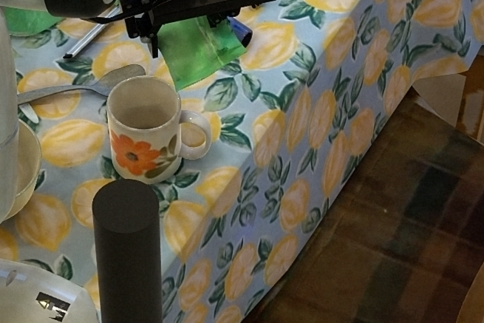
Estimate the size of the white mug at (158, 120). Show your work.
Real span ~ 12.1 cm
Endpoints: (154, 77), (165, 179)
Span in pixels = sqrt((165 - 154)**2 + (179 - 77)**2) = 103 px
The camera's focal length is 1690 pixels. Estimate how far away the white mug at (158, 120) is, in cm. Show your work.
Distance = focal length * real span / span in pixels = 1690 * 12.1 / 103 = 198.5 cm
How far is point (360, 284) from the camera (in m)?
2.24
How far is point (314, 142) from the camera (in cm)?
217.3
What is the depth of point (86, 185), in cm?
195.4
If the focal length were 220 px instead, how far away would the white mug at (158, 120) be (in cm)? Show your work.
Distance = focal length * real span / span in pixels = 220 * 12.1 / 103 = 25.8 cm
